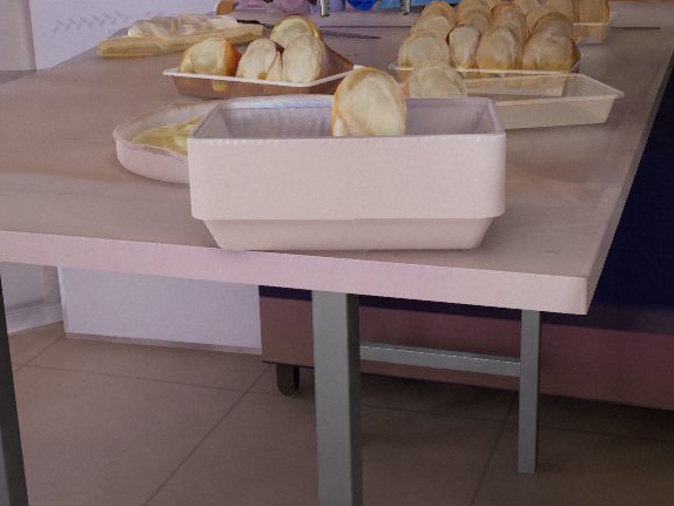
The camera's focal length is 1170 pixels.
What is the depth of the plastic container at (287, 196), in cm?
76.5
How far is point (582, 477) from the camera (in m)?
2.29
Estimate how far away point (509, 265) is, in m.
0.75
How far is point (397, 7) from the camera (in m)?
2.14
